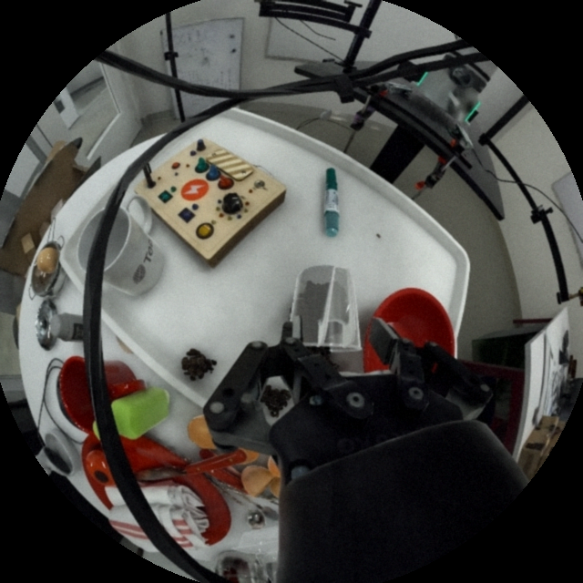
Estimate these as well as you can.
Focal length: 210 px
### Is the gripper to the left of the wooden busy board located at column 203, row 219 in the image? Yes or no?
no

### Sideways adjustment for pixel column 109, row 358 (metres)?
Just about 0.294 m to the left.

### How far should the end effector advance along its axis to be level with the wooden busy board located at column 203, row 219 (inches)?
4.1 in ahead.

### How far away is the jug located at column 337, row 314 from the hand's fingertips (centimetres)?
I estimate 0.9 cm.

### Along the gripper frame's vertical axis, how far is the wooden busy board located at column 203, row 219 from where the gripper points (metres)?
You'd move 0.091 m up.

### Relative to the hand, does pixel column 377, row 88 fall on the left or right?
For pixel column 377, row 88, it's right.

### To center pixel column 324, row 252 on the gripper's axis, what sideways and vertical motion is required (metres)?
Go 0.009 m to the right and 0.040 m up.

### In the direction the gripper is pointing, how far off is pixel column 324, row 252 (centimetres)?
14.4 cm ahead.

